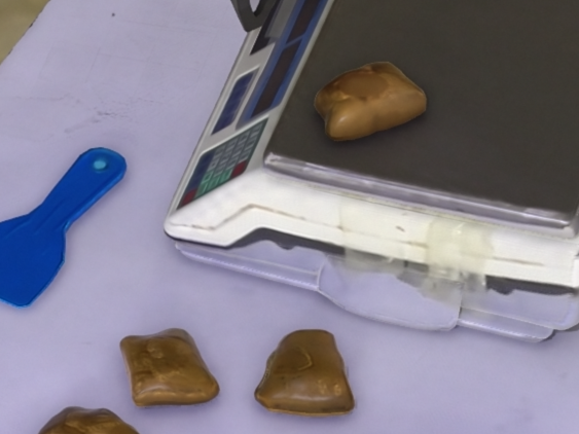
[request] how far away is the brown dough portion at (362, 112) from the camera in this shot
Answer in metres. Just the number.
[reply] 2.90
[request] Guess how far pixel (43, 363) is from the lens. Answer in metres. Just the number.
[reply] 2.90
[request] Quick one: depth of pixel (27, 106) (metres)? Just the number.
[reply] 3.10
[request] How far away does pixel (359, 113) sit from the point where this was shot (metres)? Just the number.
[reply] 2.90
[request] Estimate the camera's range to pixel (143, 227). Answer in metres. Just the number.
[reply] 3.01
